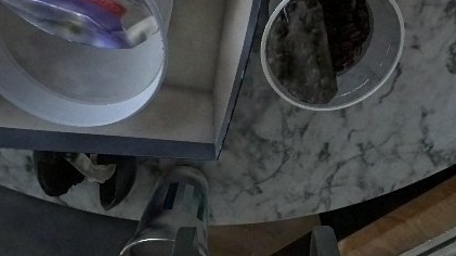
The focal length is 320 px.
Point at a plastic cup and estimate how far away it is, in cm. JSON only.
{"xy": [308, 71], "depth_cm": 22.4}
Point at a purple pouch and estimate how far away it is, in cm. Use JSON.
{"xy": [94, 17], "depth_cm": 20.3}
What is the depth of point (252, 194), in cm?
44.5
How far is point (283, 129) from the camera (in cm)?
39.4
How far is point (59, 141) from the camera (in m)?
0.251
